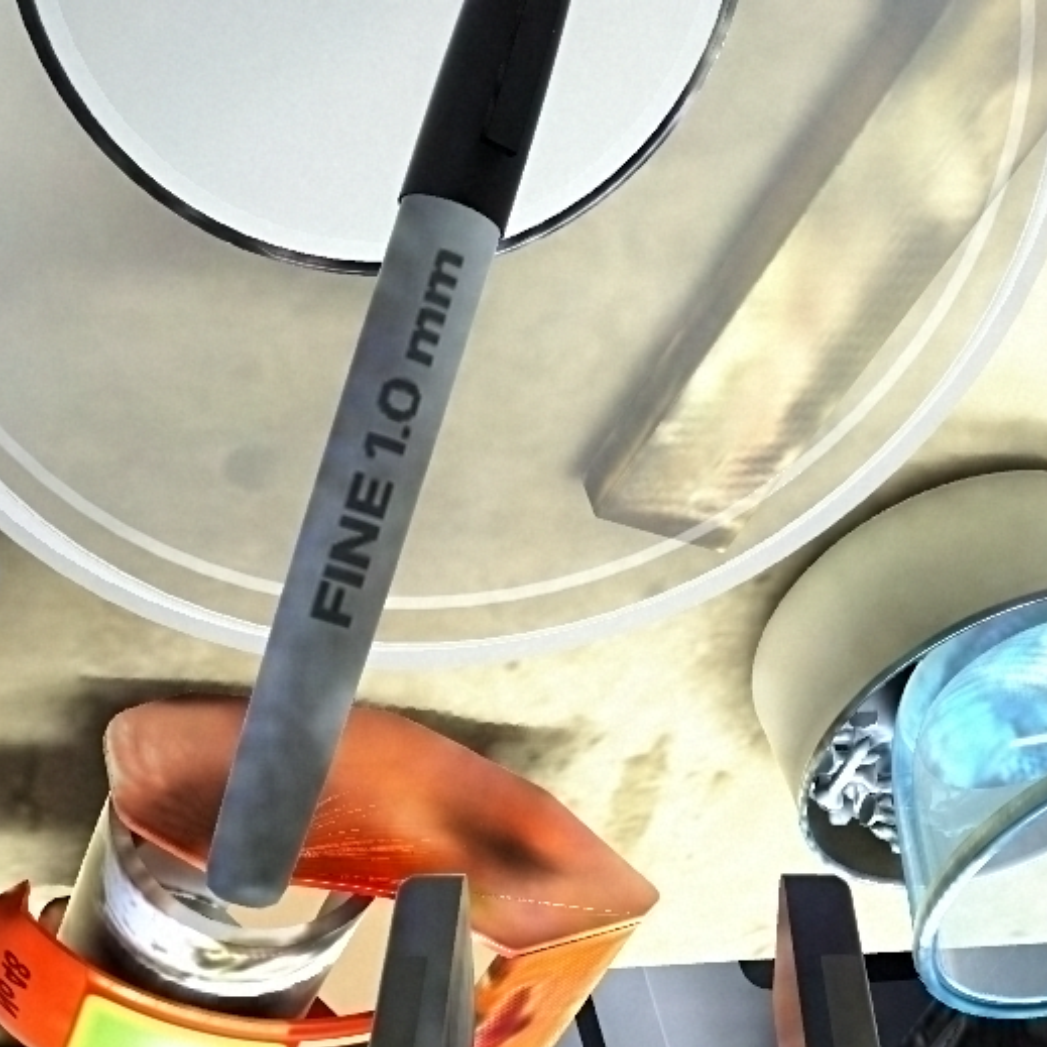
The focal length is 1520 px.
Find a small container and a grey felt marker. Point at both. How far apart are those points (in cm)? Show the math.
Small container: pixel (1005, 533), depth ≈ 26.2 cm
Grey felt marker: pixel (460, 150), depth ≈ 16.2 cm
Difference in the image plane ≈ 8.9 cm
Depth difference = 26.2 - 16.2 = 10.0 cm
Distance = √(difference in the image plane² + depth difference²) = √(8.9² + 10.0²) = 13.4 cm
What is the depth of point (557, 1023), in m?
0.283
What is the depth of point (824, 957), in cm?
13.2
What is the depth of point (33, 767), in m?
0.265
